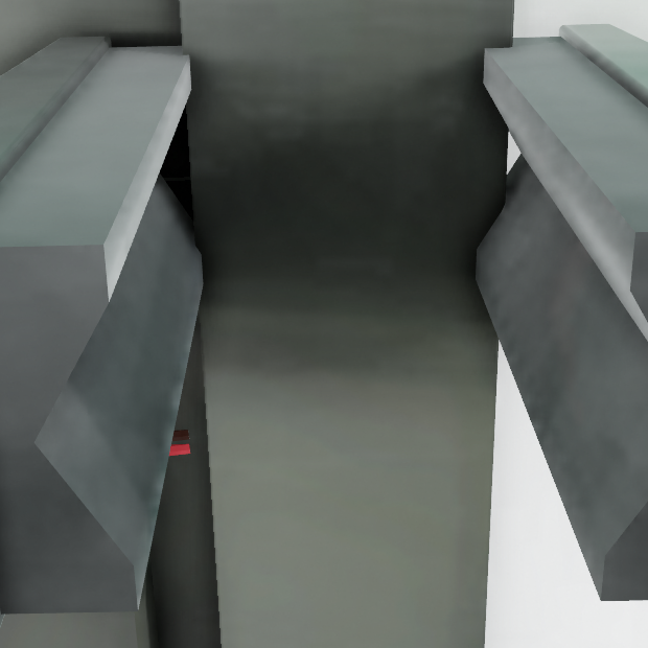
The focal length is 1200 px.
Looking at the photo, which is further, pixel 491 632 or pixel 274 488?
pixel 491 632

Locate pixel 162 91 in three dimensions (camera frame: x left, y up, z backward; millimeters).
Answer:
(12, 17, -90)

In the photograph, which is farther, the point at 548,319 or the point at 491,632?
the point at 491,632

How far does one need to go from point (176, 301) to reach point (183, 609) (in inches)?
2.08

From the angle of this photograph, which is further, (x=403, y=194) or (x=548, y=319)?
(x=403, y=194)

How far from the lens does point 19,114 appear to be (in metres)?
0.079

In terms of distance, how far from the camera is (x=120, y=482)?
0.068m

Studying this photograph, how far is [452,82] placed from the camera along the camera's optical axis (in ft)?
0.344

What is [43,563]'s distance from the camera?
0.064 m

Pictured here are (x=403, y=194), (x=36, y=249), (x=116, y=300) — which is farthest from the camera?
(x=403, y=194)

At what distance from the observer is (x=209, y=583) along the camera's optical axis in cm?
13.4

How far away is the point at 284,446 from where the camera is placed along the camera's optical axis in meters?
0.119

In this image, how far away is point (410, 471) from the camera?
12.0 centimetres

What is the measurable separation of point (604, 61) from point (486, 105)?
0.047 feet

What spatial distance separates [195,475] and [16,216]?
0.071m

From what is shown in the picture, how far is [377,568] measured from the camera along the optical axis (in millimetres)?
124

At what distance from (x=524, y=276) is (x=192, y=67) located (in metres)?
0.034

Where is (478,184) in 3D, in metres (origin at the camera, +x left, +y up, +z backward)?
(-0.014, 0.012, -0.109)

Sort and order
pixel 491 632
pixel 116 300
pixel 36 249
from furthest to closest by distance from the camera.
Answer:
pixel 491 632 → pixel 116 300 → pixel 36 249

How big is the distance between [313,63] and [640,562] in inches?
2.20

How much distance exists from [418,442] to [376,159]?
29 mm

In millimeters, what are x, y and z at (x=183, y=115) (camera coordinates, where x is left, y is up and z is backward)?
(13, 20, -114)

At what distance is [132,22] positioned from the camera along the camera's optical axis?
4.34 inches
